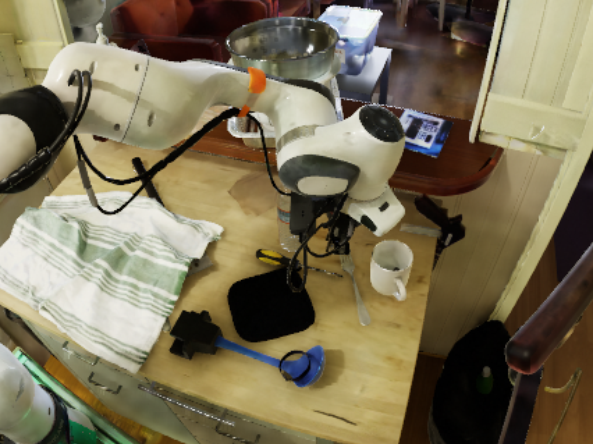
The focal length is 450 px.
- Calculate the distance from the surface at x=308, y=330 to the black block at x=203, y=340. A rough figure will do. Use a full sentence.
- The black block at x=203, y=340 lies at a distance from the surface at x=308, y=330 of about 8 in.
- What's the length of the vector from the striped towel at x=100, y=263 to the white mug at x=379, y=269? A rough figure will do. Use a full sentence.
- A string stretched from the striped towel at x=100, y=263 to the white mug at x=379, y=269 would measure 24 in.
- Give me the depth of the black block at x=203, y=340. A rough figure will do. Use a full sentence.
- The range from the camera to the black block at x=203, y=340 is 33 in.
- Give the depth of the striped towel at x=100, y=263 relative to the camera. A rough figure will do. Use a full sentence.
- The camera sees the striped towel at x=100, y=263 at a depth of 39 in.
